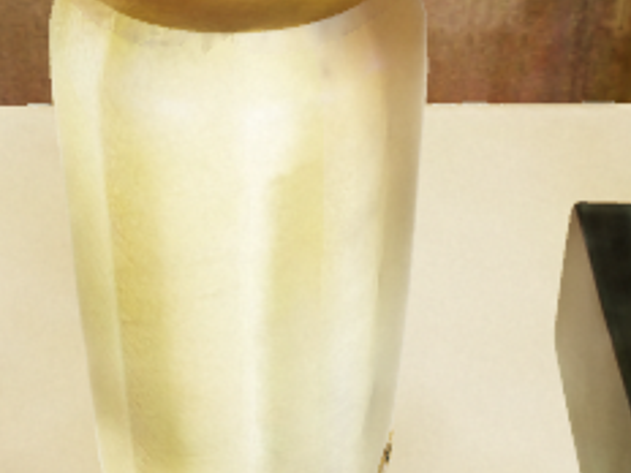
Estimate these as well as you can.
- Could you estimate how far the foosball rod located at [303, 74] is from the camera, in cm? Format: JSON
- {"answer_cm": 11.3}
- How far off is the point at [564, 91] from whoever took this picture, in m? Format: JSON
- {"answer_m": 1.111}
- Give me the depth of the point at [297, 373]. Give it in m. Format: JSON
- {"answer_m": 0.133}
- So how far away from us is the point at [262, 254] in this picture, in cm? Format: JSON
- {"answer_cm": 12.2}
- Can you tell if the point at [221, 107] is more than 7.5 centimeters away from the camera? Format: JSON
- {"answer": true}
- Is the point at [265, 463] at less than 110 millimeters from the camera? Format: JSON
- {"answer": false}
